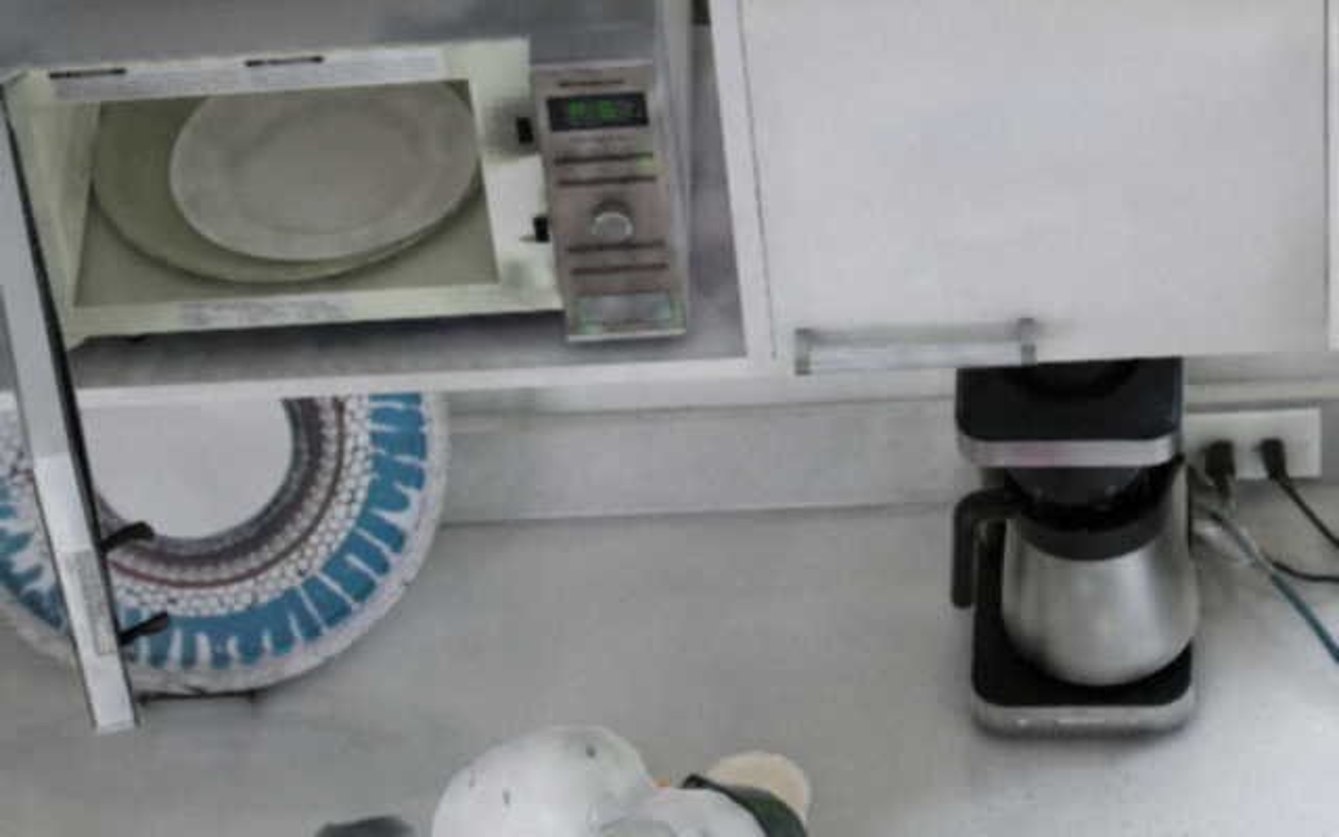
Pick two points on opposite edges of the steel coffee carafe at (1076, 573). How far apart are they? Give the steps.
Physical size ≈ 19.0 cm
Edges: (950, 585), (1192, 563)
Apparent size = sqrt((1192 - 950)^2 + (585 - 563)^2) = 243 px
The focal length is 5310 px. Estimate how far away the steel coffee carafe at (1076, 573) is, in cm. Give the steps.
Distance from the camera = focal length * physical size / apparent size = 5310 * 19.0 / 243 = 415.2 cm
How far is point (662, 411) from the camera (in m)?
4.358
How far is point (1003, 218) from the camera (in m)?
3.697
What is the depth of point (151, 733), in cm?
429.5
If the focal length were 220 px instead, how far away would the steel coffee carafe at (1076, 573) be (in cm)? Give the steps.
Distance from the camera = focal length * physical size / apparent size = 220 * 19.0 / 243 = 17.2 cm
